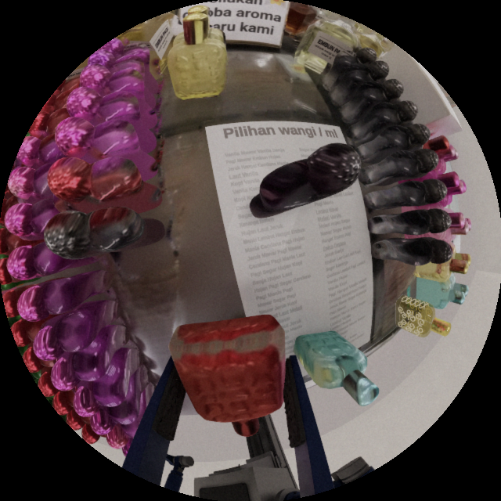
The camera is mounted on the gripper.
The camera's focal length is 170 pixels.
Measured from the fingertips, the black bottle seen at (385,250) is 20.7 cm away.
